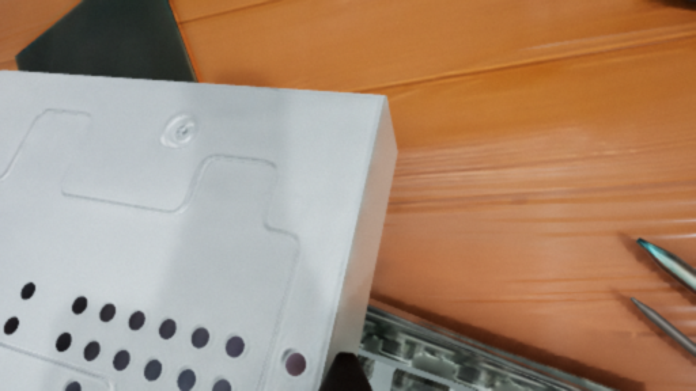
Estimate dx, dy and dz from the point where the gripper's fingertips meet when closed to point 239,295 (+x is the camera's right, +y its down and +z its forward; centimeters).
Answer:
(-2.7, -1.9, 0.1)

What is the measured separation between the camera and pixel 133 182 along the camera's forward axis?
127 millimetres

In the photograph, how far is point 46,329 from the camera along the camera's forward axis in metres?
0.114

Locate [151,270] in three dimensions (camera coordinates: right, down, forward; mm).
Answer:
(-55, 21, 114)

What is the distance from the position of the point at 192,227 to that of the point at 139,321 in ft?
0.097

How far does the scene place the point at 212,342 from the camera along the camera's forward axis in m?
0.102

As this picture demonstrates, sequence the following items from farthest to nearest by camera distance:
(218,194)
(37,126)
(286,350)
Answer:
(37,126), (218,194), (286,350)

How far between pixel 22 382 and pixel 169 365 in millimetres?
44

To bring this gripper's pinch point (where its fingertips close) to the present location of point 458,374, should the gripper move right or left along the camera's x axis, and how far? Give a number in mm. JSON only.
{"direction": "right", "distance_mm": 43}

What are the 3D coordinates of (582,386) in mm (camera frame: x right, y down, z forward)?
(82, 67, 143)

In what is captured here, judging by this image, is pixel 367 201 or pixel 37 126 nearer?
pixel 367 201

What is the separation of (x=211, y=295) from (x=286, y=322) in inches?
0.89

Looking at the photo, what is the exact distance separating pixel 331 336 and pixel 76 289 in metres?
0.077

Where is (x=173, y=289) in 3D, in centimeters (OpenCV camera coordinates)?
(-4.7, 2.6, 11.0)

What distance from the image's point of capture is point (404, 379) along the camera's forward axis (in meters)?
0.151

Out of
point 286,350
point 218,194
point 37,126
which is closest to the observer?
point 286,350

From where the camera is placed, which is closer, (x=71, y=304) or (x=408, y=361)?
(x=71, y=304)

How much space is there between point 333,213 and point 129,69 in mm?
208

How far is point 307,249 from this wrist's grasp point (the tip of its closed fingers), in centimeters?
3.3

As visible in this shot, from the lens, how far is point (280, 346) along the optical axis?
0.320 feet

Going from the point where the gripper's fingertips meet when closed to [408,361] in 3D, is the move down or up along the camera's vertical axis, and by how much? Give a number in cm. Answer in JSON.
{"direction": "down", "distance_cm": 2.1}

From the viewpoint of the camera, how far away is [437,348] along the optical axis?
0.523 feet

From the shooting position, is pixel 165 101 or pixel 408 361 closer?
pixel 165 101

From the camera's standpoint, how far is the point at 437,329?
16.0 cm

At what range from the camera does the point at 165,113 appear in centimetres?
13.5

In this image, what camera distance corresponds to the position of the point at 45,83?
6.09 inches
